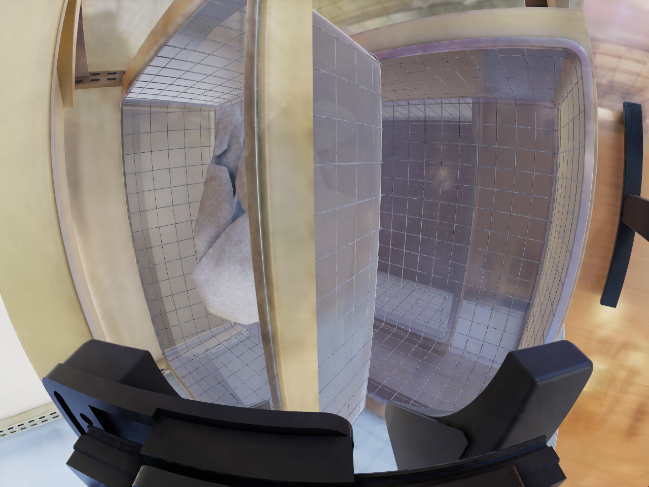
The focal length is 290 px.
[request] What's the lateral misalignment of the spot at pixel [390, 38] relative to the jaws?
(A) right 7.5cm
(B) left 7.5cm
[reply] (A)
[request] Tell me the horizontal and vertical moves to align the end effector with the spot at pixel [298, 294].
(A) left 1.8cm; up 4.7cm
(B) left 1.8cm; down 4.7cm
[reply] (A)
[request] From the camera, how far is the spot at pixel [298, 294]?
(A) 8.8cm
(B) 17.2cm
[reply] (B)
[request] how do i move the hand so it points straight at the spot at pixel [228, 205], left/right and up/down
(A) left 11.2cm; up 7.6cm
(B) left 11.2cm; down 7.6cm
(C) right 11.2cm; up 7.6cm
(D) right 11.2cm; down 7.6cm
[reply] (A)
